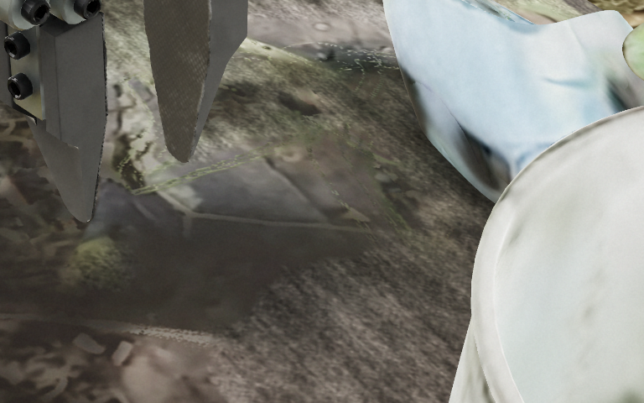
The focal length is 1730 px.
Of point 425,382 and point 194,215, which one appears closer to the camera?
point 425,382

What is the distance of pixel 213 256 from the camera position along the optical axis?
2.173 feet

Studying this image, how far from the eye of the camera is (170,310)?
636 millimetres

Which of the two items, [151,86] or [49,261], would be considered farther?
[151,86]

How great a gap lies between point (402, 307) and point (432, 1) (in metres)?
0.130

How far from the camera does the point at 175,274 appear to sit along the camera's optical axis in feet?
2.139

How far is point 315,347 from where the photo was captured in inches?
24.76

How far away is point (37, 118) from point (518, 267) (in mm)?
117

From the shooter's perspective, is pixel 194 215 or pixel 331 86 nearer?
pixel 194 215

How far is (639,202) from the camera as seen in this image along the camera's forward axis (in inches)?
16.81

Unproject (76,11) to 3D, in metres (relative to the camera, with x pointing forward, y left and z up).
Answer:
(0.333, 0.047, 0.036)

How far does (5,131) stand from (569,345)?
328 mm

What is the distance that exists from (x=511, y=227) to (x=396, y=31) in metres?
0.365

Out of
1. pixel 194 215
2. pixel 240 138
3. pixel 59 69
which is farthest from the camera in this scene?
pixel 240 138

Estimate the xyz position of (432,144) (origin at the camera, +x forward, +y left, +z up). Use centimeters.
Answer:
(75.4, -4.8, 2.5)

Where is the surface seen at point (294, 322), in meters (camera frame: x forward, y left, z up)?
(0.638, 0.010, -0.045)

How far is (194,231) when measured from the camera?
0.673 meters

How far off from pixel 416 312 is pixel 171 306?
93 millimetres

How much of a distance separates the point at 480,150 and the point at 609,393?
239 millimetres

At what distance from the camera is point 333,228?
688mm

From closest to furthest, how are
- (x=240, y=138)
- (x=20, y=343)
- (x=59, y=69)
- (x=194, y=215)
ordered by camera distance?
(x=59, y=69) < (x=20, y=343) < (x=194, y=215) < (x=240, y=138)

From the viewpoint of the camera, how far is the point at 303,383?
2.014 ft

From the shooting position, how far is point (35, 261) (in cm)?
64.8
